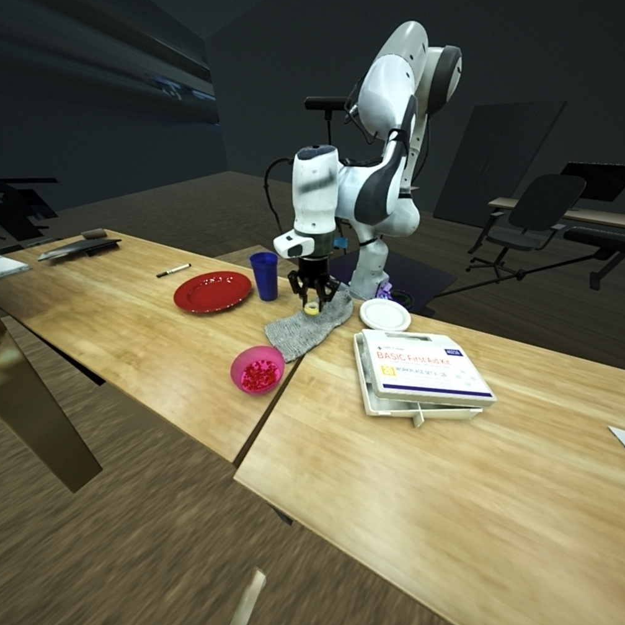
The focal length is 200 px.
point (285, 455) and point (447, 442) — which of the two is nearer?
point (285, 455)

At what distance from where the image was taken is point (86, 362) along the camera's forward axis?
0.49 metres

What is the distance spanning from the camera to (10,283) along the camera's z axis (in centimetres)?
74.8

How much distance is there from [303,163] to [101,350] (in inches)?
26.42

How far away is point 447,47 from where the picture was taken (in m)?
0.46

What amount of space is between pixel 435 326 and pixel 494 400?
289mm

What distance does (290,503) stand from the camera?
0.31 metres

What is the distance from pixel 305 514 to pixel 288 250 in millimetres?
444

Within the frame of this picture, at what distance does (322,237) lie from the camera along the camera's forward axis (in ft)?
1.32

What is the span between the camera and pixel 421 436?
15.26 inches

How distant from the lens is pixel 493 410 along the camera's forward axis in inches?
16.98

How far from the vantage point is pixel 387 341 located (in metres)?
0.48

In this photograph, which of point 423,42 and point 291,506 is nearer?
point 291,506

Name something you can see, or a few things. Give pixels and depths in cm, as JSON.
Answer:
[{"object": "red plate", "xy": [212, 297], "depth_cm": 70.7}, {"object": "blue cup", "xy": [265, 266], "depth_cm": 60.7}, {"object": "white plate", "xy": [378, 317], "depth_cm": 63.6}, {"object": "pink bowl", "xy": [242, 360], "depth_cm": 47.8}]

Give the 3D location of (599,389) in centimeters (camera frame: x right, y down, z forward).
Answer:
(67.9, 18.3, 47.6)

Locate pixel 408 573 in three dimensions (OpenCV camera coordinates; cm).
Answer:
(12.7, 34.4, 26.1)

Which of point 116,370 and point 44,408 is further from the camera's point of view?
point 44,408

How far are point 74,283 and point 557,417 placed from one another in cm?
150.3
